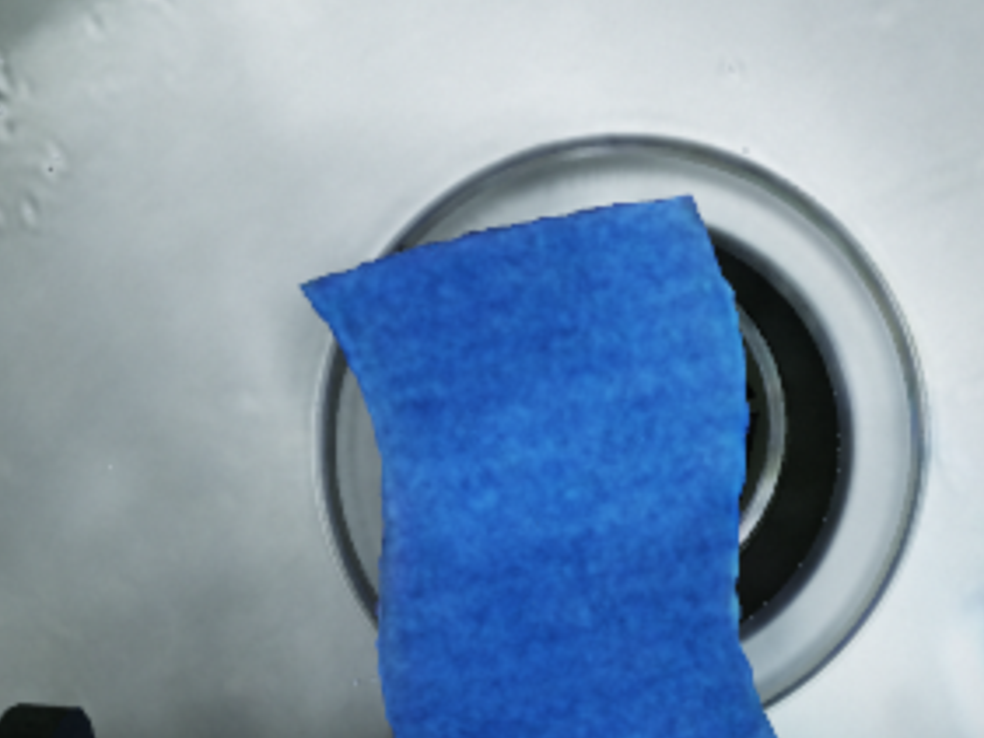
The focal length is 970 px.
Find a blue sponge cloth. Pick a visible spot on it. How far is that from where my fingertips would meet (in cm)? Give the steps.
Where the fingertips would meet: at (567, 721), depth ≈ 9.2 cm
Blue sponge cloth: at (558, 449), depth ≈ 16.1 cm
Ahead = object depth - fingertip depth = 16.1 - 9.2 = 6.9 cm
Right of the fingertips ≈ 0.1 cm
Down from the fingertips ≈ -2.8 cm
Straight-line distance = √(ahead² + right² + down²) = √(6.9² + 0.1² + (-2.8)²) = 7.4 cm
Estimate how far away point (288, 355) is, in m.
0.18
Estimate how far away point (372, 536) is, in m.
0.18
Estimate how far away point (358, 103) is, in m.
0.17
